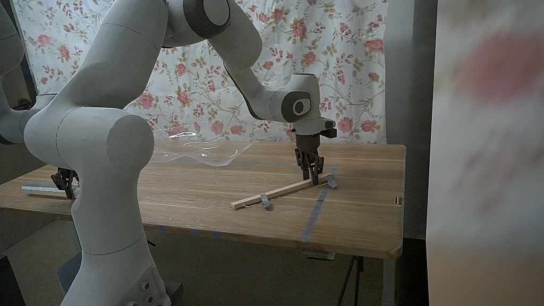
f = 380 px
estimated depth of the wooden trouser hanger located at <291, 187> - 1.2 meters.
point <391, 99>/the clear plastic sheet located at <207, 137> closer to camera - The clear plastic sheet located at <207, 137>.
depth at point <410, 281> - 2.0 meters.
